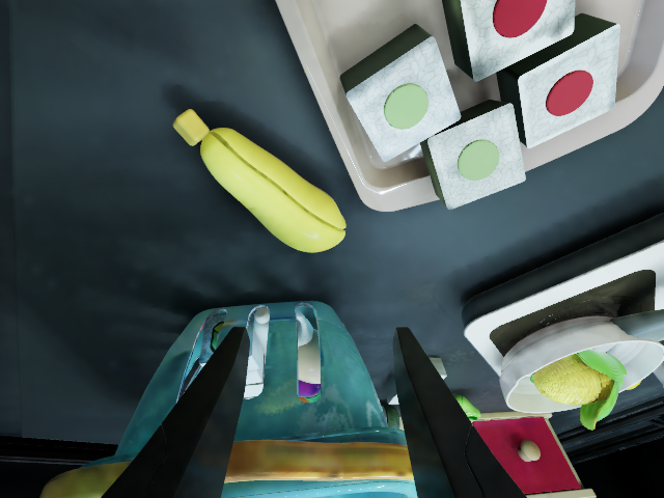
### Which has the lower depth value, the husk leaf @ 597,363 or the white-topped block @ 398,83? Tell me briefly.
Looks like the white-topped block.

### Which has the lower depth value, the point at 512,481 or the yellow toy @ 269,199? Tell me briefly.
Looks like the point at 512,481.

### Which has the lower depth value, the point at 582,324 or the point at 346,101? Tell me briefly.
Looks like the point at 346,101.

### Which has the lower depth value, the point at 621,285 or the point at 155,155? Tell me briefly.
Looks like the point at 155,155.

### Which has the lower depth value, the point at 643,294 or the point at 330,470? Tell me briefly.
Looks like the point at 330,470.

